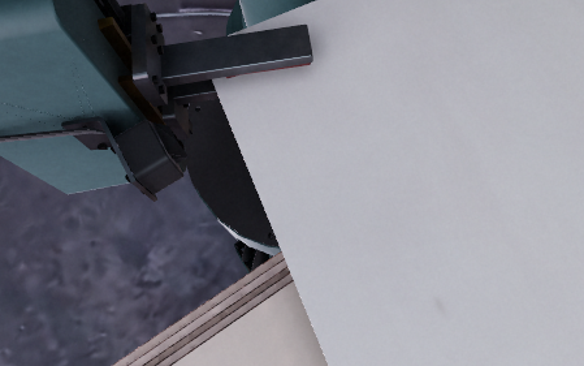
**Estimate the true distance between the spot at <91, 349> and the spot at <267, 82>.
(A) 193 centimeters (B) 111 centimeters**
B

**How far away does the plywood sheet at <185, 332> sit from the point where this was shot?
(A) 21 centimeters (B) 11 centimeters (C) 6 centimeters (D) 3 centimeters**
A

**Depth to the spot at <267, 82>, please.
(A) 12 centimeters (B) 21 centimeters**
B

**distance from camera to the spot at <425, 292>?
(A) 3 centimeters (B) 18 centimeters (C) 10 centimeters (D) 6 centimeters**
B

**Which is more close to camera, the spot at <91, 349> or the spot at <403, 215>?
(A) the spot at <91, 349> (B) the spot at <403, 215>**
B

